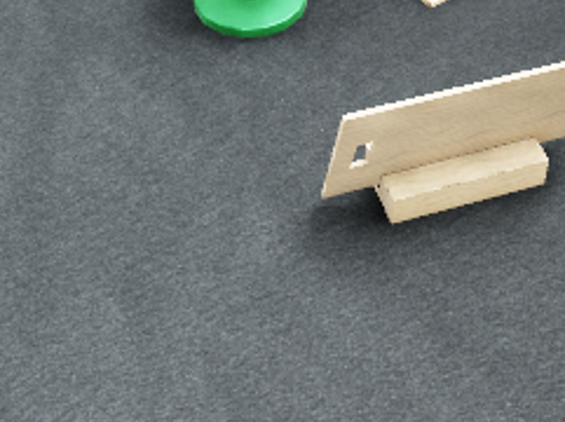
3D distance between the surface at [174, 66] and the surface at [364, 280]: 0.283 m
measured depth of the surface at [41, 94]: 1.040 m
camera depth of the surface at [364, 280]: 0.903 m
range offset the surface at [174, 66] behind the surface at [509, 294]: 0.167 m
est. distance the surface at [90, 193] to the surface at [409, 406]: 0.312 m
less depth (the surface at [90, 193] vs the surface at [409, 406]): The surface at [409, 406]
